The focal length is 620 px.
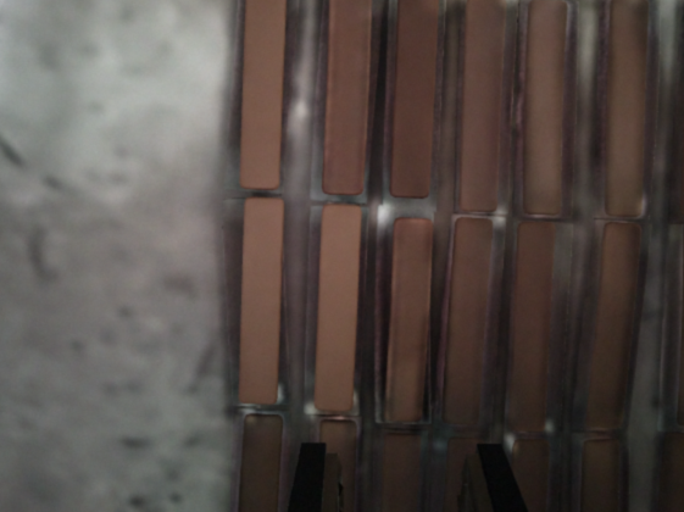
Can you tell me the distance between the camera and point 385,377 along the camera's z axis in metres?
0.197

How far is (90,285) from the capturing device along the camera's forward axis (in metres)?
0.198

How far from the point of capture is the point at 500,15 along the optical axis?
0.185m

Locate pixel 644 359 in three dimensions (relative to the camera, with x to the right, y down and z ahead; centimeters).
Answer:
(9.6, 3.3, 19.5)

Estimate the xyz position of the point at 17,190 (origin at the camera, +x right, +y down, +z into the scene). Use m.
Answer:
(-0.102, -0.020, 0.196)

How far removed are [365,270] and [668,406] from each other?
0.106 m

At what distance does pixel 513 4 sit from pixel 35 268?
0.170 m

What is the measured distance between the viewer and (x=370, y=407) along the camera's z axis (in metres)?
0.199

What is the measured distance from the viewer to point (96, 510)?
0.669 feet

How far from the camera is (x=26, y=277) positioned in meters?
0.198

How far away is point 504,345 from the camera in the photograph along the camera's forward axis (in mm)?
196

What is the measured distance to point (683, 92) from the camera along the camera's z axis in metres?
0.186

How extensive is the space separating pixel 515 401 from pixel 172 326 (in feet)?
0.366

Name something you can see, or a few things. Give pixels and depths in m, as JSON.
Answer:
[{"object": "brown strip", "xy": [354, 124], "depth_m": 0.188}]

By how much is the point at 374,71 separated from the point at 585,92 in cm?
6.6
